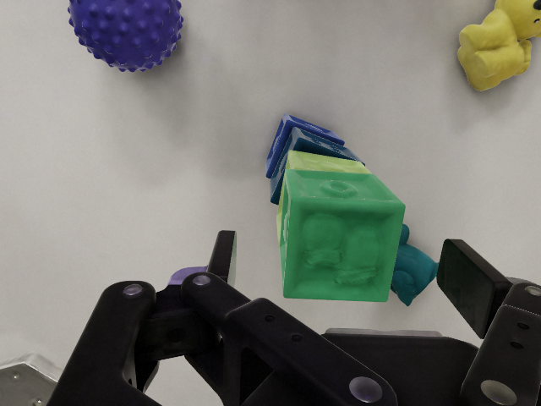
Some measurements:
What is the distance between the camera and the green cube? [millimeters]
=> 181 millimetres
To center the gripper's aim on the yellow toy located at <490, 54>, which vertical direction in the camera picture?
=> up
Measure the gap from the fingertips to the blue block located at <274, 156>. [millimeters]
=> 173 millimetres
How far left/right must the TCP travel to sit in line with the dark blue block located at <303, 142>? [millimeters]
=> 3 millimetres to the left
Figure out whether the yellow toy located at <490, 54> lies left or right of the hand.
=> right
Tell me how to nudge the arm so it's aiming right at the point at <110, 51>. [millimeters]
=> 144 millimetres to the left, 83 millimetres up
Please report the left/right offset of the green cube from the gripper. [millimeters]
=> 5 millimetres to the left
